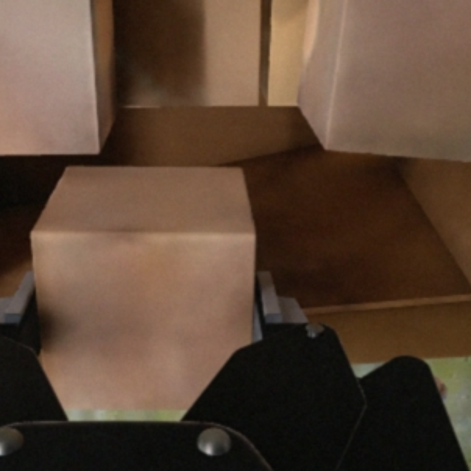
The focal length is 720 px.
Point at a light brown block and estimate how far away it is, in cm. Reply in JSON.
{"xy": [116, 300], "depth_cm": 18.7}
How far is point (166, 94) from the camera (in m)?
0.272
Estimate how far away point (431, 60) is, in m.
0.209
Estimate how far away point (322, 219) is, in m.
0.317
